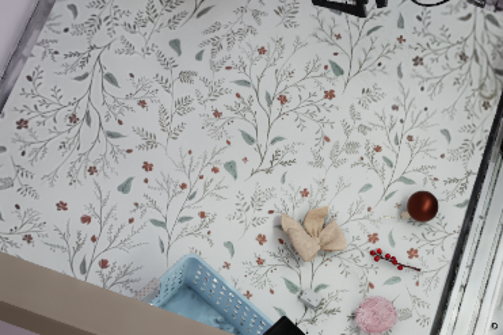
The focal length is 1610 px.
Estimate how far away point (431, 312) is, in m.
2.38
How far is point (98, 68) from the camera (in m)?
2.45
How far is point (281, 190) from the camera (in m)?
2.42
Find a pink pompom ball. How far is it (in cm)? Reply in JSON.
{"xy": [377, 313], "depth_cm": 230.9}
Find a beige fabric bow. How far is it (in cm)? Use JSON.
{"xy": [323, 238], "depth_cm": 237.8}
